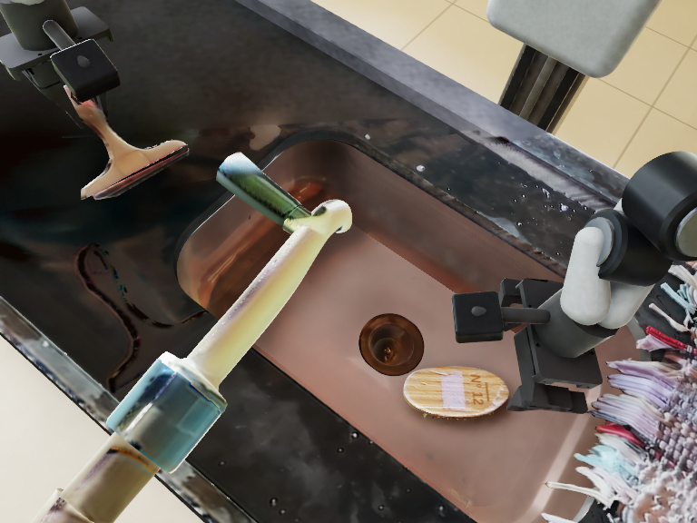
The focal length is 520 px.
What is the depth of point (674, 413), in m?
0.524
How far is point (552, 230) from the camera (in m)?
0.630
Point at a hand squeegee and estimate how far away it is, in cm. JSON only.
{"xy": [131, 156], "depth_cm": 57.2}
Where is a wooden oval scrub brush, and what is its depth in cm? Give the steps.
Position in the image: (454, 384)
Edge pixels: (402, 393), (509, 393)
Size in the image = 509 - 402 = 107 px
Physical size ≈ 12.9 cm
Distance from the camera = focal length · physical size / size in the image = 520 · 12.9 / 107 = 62.7 cm
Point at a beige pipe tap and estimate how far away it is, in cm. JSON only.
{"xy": [169, 423], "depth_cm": 23.4}
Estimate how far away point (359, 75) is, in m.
0.734
